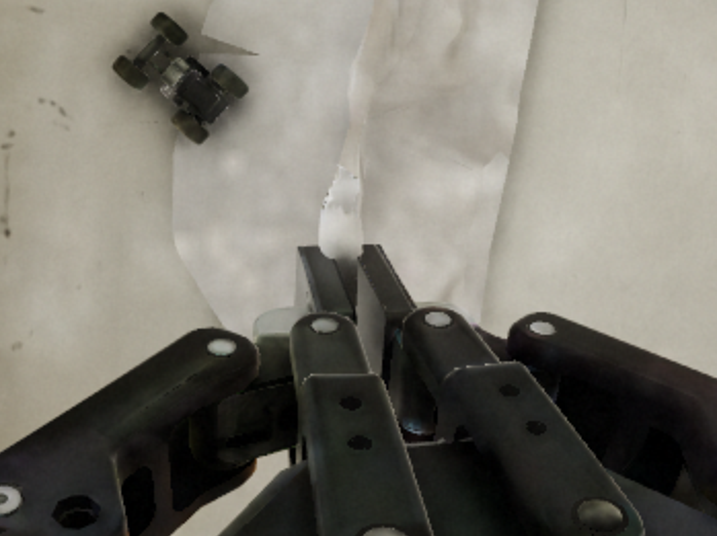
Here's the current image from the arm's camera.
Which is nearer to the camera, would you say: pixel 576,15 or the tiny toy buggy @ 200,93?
the tiny toy buggy @ 200,93
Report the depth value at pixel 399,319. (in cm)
around 13.8 centimeters
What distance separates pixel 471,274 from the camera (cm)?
around 26.1 centimeters
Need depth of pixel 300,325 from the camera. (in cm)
around 12.6 centimeters
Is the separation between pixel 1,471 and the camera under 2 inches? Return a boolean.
false
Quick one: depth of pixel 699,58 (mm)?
around 265 millimeters
